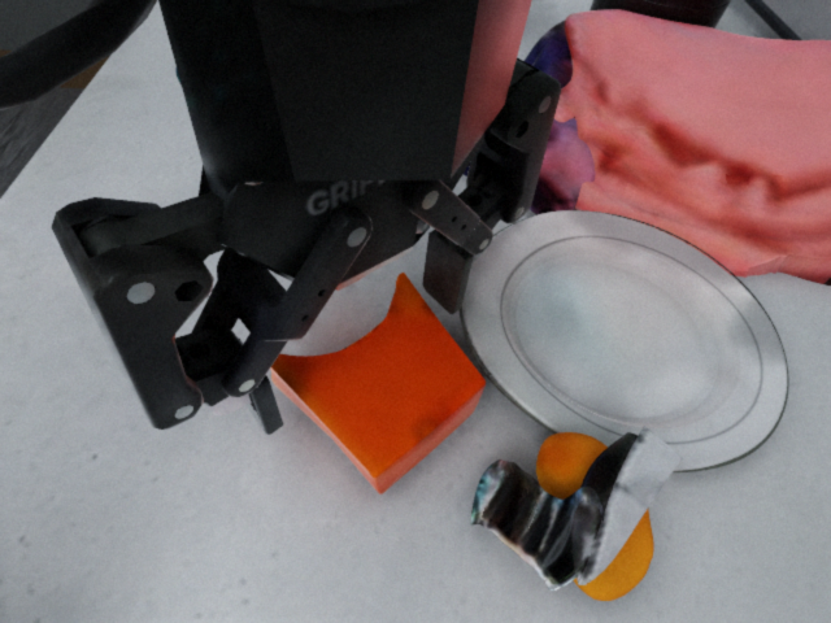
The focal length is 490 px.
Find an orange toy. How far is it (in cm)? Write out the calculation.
Pixel: (579, 526)
Edge pixels: (546, 583), (590, 436)
Apparent size = sqrt((590 - 546)**2 + (583 - 436)**2) = 153 px
True size ~ 5.3 cm
Depth = focal length * true size / apparent size = 490 * 5.3 / 153 = 17.0 cm
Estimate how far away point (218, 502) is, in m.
0.196
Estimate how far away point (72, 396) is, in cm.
22.0
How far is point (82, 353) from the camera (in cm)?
23.3
